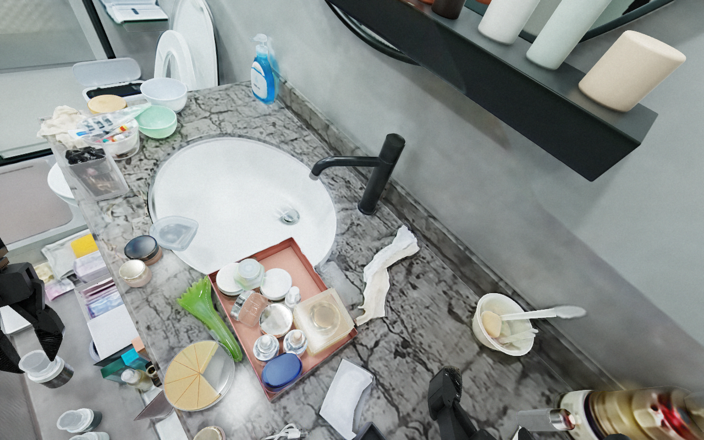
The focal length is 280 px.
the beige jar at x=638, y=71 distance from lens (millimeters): 233
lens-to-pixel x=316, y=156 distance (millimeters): 739
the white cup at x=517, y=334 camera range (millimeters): 489
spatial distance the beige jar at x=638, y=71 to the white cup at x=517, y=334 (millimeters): 419
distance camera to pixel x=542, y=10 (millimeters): 319
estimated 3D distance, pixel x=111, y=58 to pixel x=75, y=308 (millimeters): 1323
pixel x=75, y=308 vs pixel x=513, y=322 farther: pixel x=75, y=308
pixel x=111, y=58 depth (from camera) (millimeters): 1392
